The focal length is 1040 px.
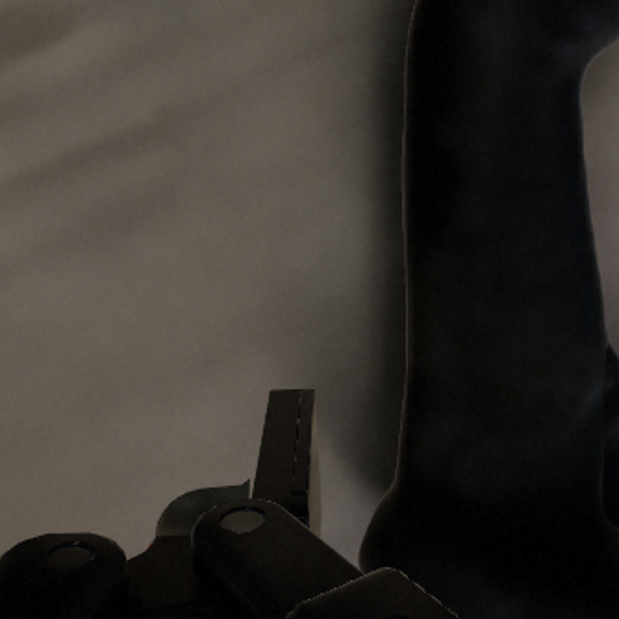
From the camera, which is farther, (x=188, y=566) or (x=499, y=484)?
(x=499, y=484)

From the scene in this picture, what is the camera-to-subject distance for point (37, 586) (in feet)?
0.346

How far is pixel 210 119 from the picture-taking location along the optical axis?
0.232 m

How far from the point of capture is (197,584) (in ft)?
0.373

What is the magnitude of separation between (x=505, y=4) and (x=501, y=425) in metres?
0.081

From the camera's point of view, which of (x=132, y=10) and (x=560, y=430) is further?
(x=132, y=10)

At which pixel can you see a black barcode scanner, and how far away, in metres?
(508, 501), 0.206 metres

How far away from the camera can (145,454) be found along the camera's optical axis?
0.254 m

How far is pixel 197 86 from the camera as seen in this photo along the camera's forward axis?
23.0 centimetres

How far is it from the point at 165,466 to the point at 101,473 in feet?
0.053

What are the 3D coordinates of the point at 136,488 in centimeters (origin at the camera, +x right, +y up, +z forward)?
(-4.3, -4.4, 25.6)

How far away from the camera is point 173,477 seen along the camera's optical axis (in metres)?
0.255

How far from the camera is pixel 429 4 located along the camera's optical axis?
202mm

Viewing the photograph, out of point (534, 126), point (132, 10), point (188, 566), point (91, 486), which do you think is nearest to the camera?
point (188, 566)

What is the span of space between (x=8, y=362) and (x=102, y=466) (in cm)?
3.4

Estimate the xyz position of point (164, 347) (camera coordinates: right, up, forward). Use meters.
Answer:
(-0.035, -0.009, 0.246)

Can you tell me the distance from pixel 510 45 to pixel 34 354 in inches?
5.17

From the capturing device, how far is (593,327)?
0.675 feet
